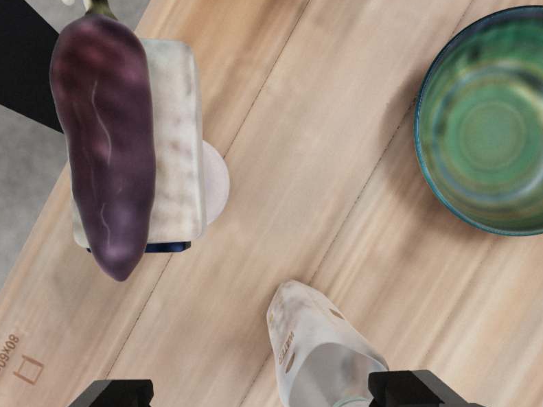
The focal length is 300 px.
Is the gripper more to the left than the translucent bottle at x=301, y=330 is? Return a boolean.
True
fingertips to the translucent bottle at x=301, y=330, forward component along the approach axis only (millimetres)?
Approximately 109 millimetres.
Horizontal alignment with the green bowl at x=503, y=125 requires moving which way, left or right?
Right!
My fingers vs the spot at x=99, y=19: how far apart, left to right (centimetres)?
Estimate: 7.2 centimetres left.
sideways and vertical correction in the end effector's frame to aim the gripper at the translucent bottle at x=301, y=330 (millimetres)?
The gripper should go 29 millimetres right and 21 millimetres down.
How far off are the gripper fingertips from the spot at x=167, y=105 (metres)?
About 0.150 metres.
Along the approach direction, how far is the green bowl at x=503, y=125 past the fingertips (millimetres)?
Looks like 246 millimetres.
